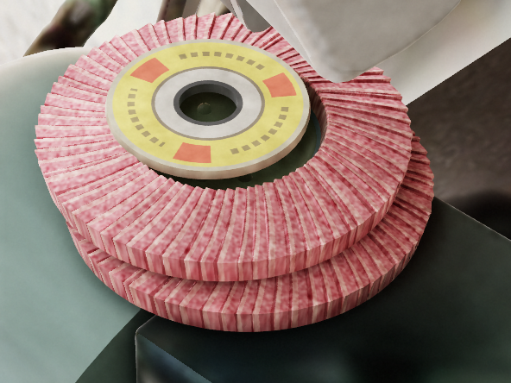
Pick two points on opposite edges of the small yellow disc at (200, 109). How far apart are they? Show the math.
Actual size ≈ 5.6 cm
Edges: (105, 109), (310, 109)
Size in pixels = 310 − 105 = 205 px
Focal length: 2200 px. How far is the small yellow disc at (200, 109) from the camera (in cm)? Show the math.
Distance from the camera = focal length × actual size ÷ size in pixels = 2200 × 5.6 ÷ 205 = 60.1 cm
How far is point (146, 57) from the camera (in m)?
0.61
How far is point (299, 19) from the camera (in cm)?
44.3
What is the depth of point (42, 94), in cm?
64.3
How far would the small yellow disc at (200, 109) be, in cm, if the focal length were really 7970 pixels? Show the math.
Distance from the camera = focal length × actual size ÷ size in pixels = 7970 × 5.6 ÷ 205 = 217.7 cm
